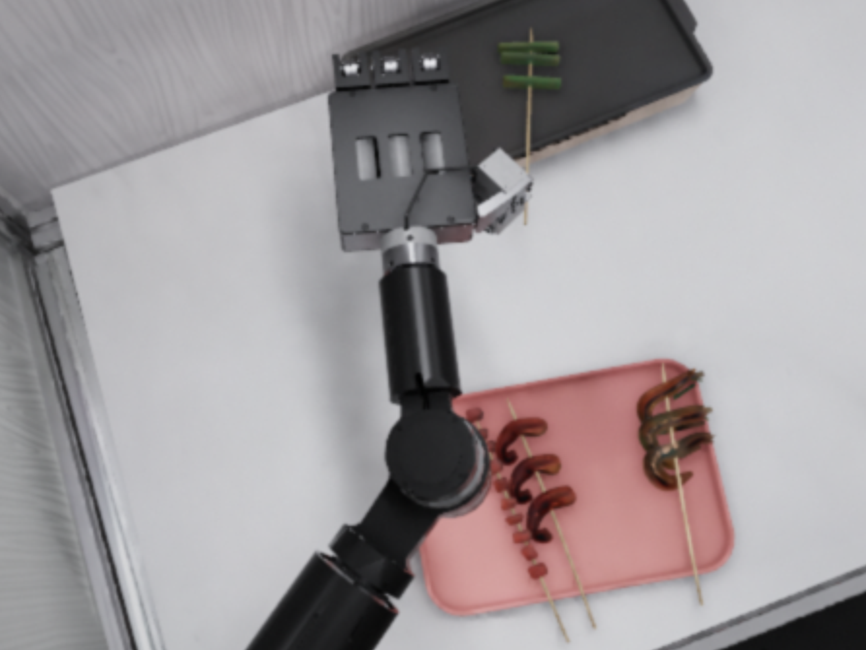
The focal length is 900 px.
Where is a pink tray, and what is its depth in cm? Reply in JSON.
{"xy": [622, 530], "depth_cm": 89.4}
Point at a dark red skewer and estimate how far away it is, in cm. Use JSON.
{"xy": [548, 505], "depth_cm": 88.8}
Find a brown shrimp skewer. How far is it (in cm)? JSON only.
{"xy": [657, 394], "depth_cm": 91.5}
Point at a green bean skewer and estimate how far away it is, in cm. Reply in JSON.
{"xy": [509, 55], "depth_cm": 97.4}
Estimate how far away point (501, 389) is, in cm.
92.9
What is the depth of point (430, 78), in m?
0.696
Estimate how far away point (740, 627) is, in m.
0.880
